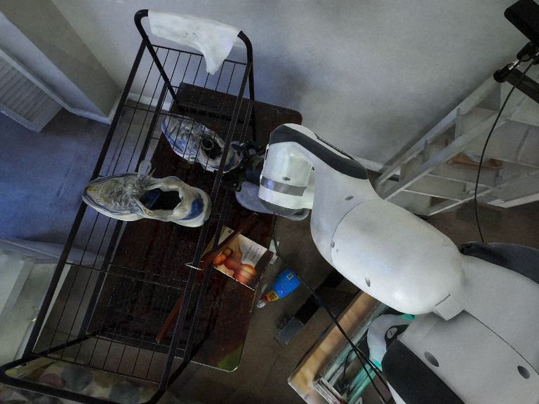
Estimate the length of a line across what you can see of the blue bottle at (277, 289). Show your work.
Real size: about 20.3 cm
Edges: (267, 298), (295, 275)
Apparent size = sqrt((295 - 267)^2 + (298 - 275)^2) = 36 px
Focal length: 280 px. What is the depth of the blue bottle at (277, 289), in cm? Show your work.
Depth = focal length * real size / apparent size = 280 * 20.3 / 36 = 157.9 cm
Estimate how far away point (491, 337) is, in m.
0.251
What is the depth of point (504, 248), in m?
0.288
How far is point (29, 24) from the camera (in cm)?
117.3
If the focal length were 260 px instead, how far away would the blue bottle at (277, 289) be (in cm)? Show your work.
Depth = focal length * real size / apparent size = 260 * 20.3 / 36 = 146.6 cm
